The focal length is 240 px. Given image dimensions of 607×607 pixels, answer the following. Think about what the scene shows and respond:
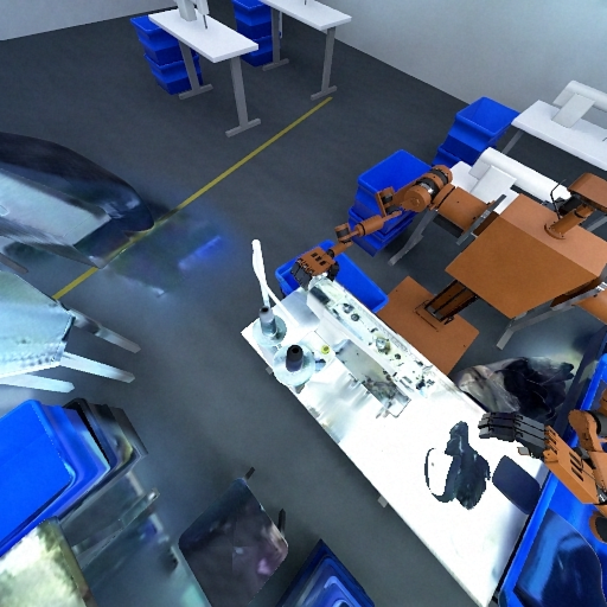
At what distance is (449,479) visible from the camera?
0.870 metres

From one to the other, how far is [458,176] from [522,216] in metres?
1.147

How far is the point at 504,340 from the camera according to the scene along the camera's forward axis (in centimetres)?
186.9

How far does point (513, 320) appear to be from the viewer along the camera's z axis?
1.952 metres

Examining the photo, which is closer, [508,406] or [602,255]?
[602,255]

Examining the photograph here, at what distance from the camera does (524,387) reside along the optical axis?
126.7cm

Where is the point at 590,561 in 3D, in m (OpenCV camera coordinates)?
(0.929, 0.833, 0.783)

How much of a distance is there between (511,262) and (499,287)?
0.114 meters

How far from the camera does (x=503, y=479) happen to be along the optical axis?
0.881 m

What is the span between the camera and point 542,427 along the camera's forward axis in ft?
2.455

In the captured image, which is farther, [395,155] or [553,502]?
[395,155]

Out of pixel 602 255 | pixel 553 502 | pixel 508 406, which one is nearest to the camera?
pixel 602 255

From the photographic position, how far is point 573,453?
2.381 feet

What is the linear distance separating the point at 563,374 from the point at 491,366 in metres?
0.306

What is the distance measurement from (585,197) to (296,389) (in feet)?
3.218

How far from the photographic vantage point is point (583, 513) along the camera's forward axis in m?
0.876

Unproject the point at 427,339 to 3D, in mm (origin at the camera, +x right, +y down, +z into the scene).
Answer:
(786, 229, 1536)
